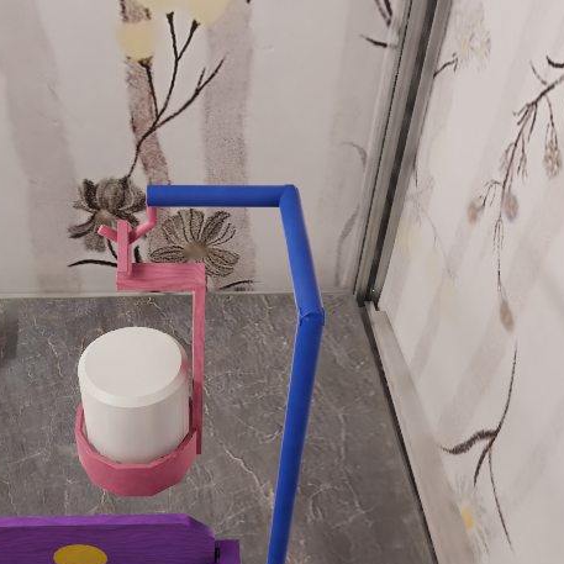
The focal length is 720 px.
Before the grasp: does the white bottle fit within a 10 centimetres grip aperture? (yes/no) yes
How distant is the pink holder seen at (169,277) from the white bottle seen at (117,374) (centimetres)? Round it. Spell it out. seven centimetres
